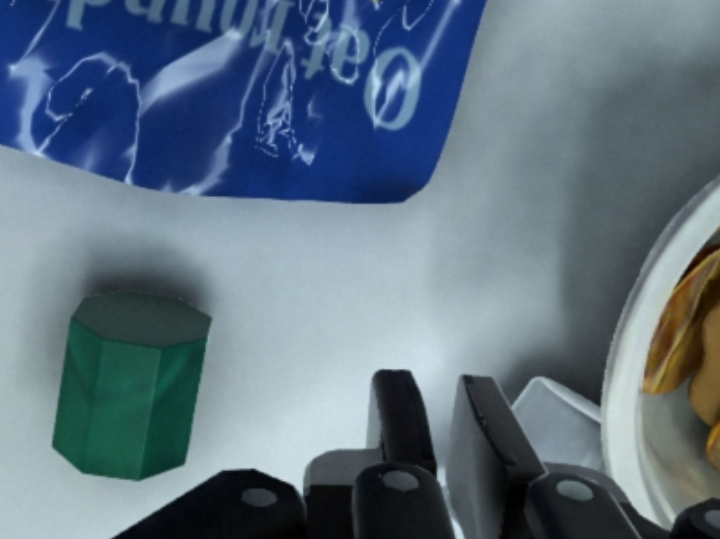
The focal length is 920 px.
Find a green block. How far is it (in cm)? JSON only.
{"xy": [129, 343], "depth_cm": 23.7}
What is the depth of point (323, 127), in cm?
23.5
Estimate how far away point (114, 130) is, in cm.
22.2
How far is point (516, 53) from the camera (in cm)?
26.0
